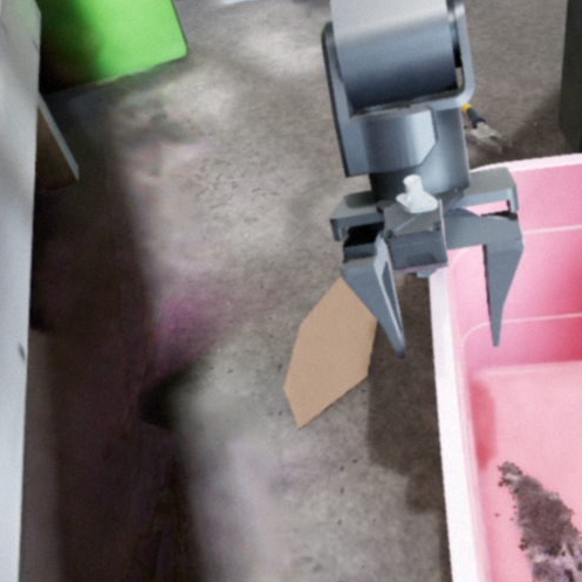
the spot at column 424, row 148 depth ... 34 cm.
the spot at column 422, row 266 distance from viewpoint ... 29 cm.
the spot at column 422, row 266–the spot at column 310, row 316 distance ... 43 cm.
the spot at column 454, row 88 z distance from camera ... 35 cm.
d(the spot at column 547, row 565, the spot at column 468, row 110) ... 65 cm.
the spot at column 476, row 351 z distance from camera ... 60 cm.
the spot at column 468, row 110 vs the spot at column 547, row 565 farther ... The spot at column 468, row 110.
